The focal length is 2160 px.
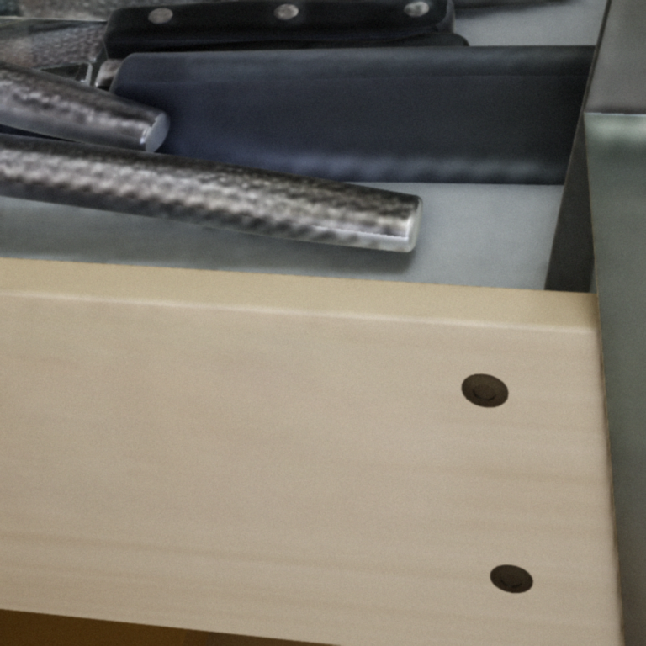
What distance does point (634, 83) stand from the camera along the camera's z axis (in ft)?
1.281

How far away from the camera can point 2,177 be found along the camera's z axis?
595mm

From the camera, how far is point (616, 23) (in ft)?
1.325

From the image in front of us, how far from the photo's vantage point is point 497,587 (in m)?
0.498

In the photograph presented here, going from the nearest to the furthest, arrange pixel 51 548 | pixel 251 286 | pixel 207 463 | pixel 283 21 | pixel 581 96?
pixel 251 286 < pixel 207 463 < pixel 51 548 < pixel 581 96 < pixel 283 21

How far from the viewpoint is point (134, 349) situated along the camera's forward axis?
0.469m

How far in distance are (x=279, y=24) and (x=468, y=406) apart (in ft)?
0.717

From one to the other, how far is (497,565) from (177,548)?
3.10 inches

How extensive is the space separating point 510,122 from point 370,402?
151mm

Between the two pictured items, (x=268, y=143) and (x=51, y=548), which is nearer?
(x=51, y=548)

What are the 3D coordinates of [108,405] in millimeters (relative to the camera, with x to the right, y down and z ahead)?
(-48, 18, 485)

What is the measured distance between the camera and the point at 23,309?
1.536ft

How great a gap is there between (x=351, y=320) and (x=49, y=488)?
10.5cm

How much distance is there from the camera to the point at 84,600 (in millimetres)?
542

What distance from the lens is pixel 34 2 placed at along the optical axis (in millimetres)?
669

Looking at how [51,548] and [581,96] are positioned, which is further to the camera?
[581,96]

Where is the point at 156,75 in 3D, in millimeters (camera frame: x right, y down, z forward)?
(-47, -70, 609)
